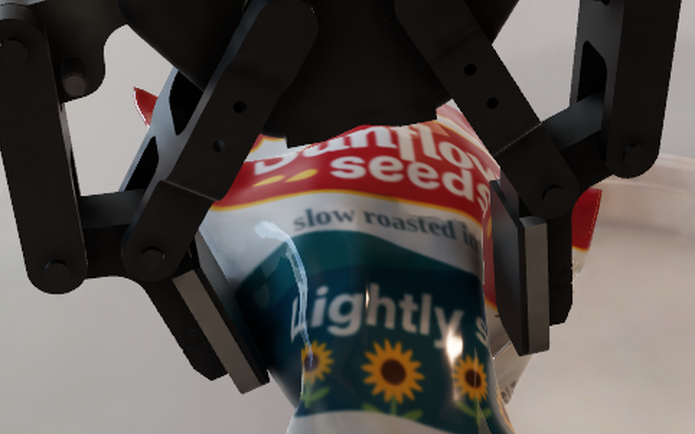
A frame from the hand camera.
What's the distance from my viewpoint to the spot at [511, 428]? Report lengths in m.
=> It's 0.292 meters away.
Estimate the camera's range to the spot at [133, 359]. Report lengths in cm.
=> Close to 50.6 centimeters.
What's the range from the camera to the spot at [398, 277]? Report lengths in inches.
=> It's 11.4 inches away.
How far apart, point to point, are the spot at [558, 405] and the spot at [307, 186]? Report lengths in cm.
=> About 19.7 centimeters apart.
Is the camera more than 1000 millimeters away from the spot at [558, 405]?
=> No.
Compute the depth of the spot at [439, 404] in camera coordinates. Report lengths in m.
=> Close to 0.275 meters.
